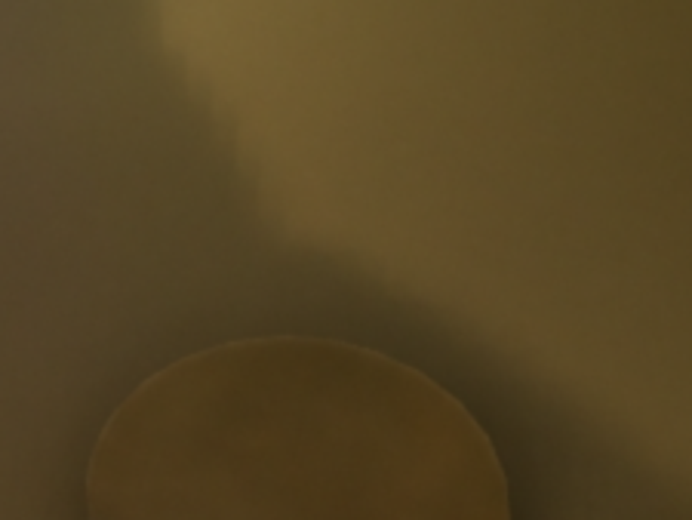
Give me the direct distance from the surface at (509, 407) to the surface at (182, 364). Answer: 3.9 centimeters.
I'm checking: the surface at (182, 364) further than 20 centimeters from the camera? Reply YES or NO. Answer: NO.
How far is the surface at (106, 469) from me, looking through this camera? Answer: 10.2 centimeters.
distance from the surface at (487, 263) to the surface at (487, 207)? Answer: 1.4 centimeters.
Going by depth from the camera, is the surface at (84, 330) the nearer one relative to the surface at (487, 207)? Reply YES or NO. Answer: YES.
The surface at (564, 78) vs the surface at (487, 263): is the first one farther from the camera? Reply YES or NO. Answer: YES.
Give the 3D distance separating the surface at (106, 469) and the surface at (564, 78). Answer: 12.4 centimeters.
